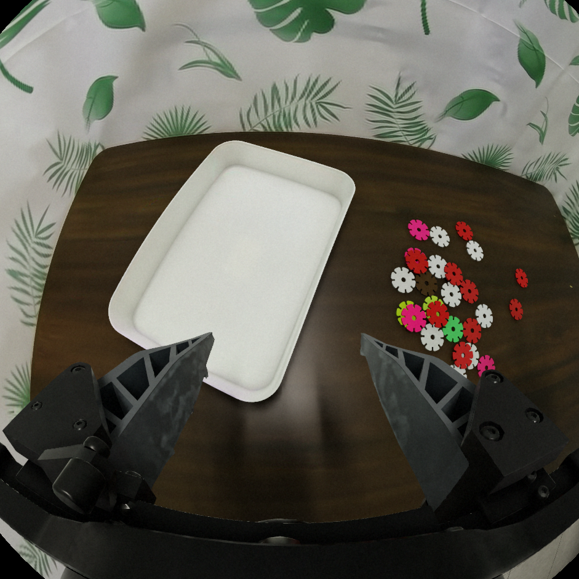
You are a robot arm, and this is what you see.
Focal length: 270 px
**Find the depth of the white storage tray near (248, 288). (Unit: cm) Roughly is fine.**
28cm.

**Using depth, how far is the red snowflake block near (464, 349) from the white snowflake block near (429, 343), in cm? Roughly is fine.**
5cm.

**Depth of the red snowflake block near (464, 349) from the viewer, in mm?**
261mm.

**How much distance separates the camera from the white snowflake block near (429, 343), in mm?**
265mm.

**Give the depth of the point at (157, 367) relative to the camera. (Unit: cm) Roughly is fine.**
8cm.

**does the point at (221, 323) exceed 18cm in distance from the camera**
Yes.

